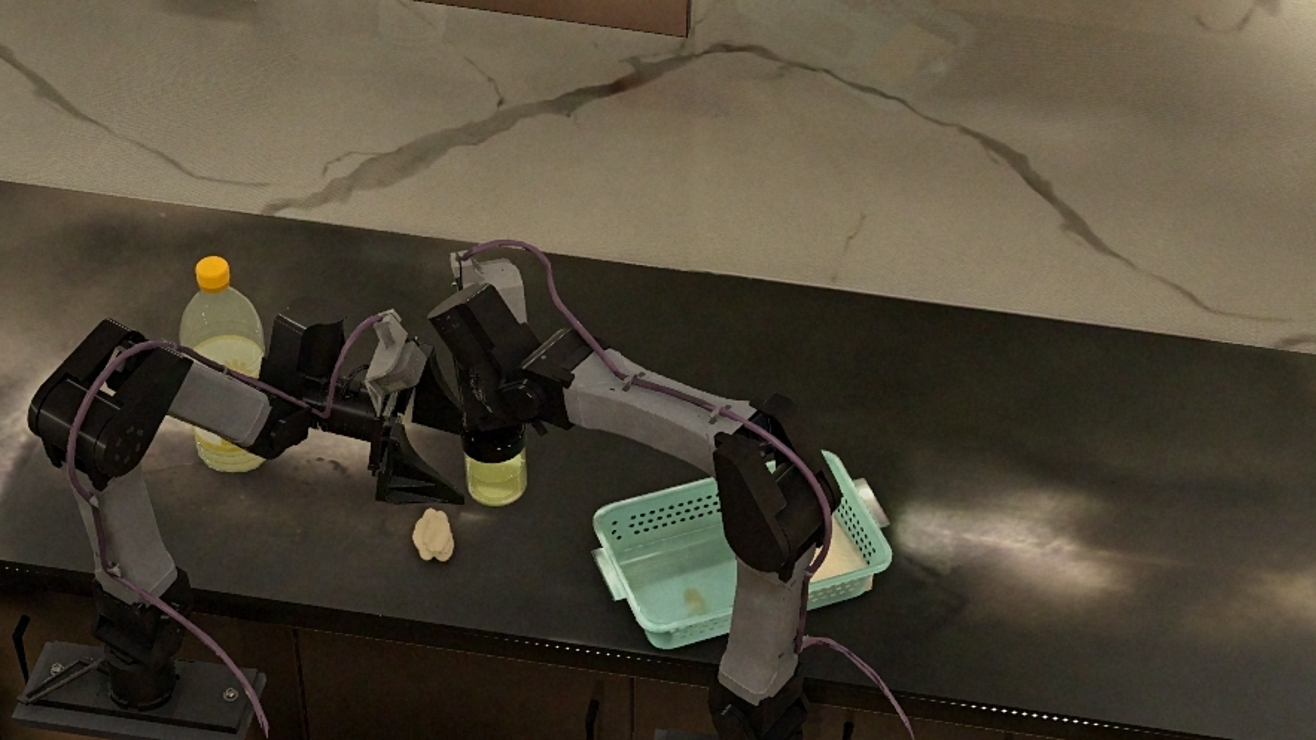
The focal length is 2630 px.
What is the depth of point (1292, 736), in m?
2.609
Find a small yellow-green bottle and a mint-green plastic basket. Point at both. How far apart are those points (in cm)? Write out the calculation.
Small yellow-green bottle: at (499, 490), depth ≈ 264.7 cm
Mint-green plastic basket: at (670, 559), depth ≈ 274.8 cm
Difference across the image ≈ 18.7 cm
Depth difference = 274.8 - 264.7 = 10.1 cm
Straight-line distance = sqrt(difference across the image^2 + depth difference^2) = sqrt(18.7^2 + 10.1^2) = 21.3 cm
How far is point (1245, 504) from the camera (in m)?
2.842
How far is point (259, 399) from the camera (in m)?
2.507
